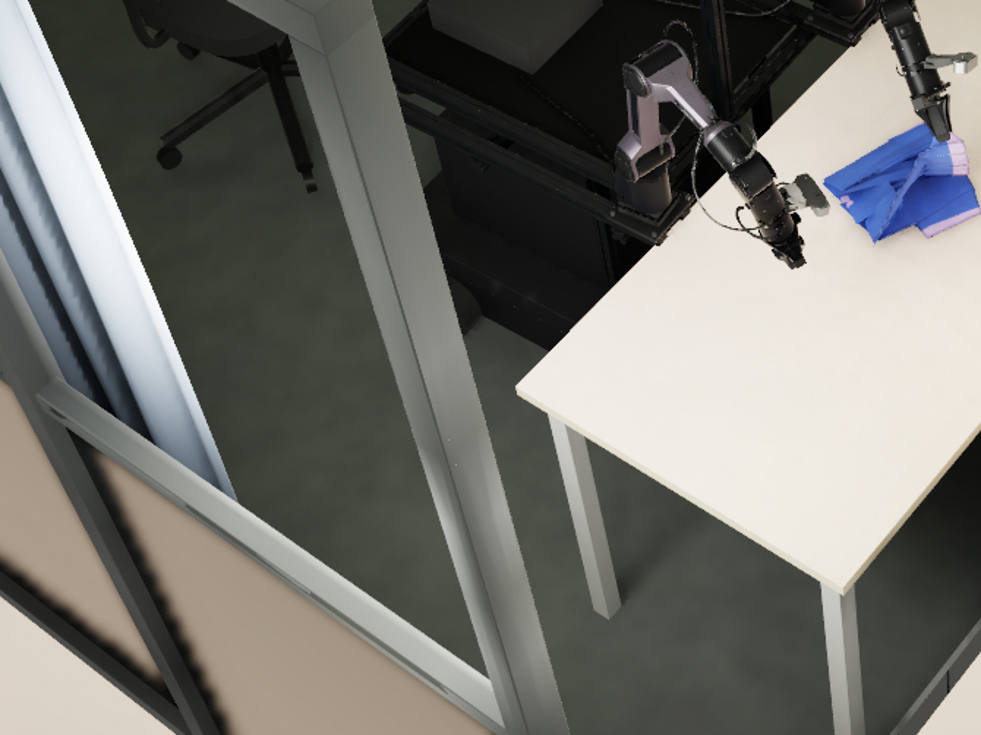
Tell me the distance between the camera and the blue garment. -> 4.13 m
Does the blue garment fit in 0.18 m of space side to side? (yes/no) -> No
